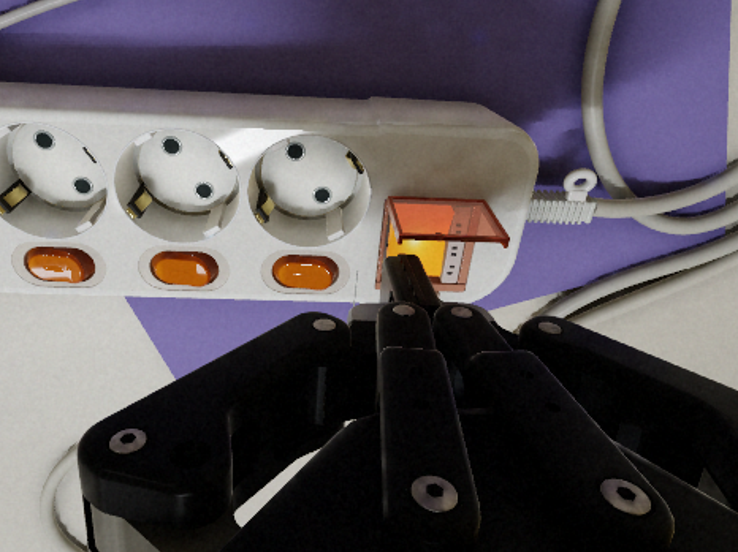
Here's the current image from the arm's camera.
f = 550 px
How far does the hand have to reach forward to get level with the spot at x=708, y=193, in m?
0.051 m.
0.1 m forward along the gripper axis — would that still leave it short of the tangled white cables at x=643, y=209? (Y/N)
N.
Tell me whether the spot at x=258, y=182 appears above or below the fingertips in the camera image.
Above.
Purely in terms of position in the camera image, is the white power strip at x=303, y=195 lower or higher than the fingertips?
Higher.
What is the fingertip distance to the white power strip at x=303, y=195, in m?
0.049 m.
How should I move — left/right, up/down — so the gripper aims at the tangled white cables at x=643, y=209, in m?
Right 0.102 m, up 0.009 m.
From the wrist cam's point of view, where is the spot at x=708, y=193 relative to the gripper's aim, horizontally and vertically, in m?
Right 0.132 m, up 0.013 m.
